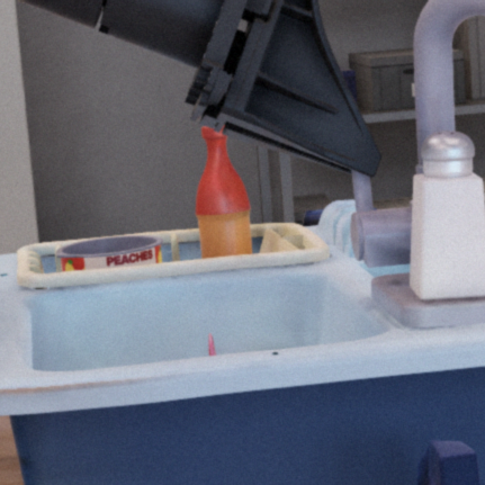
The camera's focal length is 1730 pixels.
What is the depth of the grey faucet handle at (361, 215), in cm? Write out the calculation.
True size ≈ 4.4 cm
Edge pixels: (360, 260), (362, 174)
Size in pixels = √((362 − 360)² + (260 − 174)²) = 86 px
Depth = focal length × true size ÷ size in pixels = 1730 × 4.4 ÷ 86 = 88.5 cm
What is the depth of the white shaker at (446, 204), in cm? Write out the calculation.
True size ≈ 8.0 cm
Edge pixels: (442, 130), (452, 298)
Size in pixels = √((452 − 442)² + (298 − 130)²) = 168 px
Depth = focal length × true size ÷ size in pixels = 1730 × 8.0 ÷ 168 = 82.4 cm
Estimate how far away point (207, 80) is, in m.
0.832
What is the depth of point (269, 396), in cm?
79.3
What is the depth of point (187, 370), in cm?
77.1
